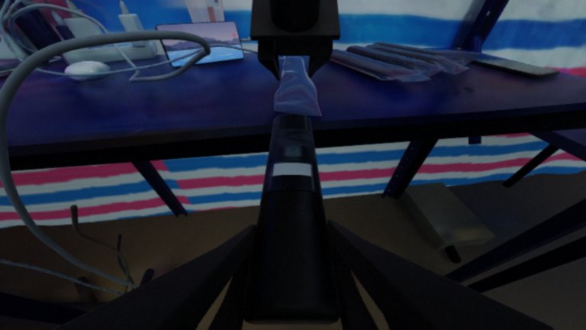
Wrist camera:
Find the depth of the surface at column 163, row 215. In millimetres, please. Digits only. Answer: 967
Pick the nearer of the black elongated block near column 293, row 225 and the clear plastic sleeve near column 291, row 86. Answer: black elongated block
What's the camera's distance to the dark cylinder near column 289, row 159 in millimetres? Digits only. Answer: 132
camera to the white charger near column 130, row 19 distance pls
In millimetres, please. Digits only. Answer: 381
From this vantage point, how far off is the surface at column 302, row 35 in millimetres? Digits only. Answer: 201
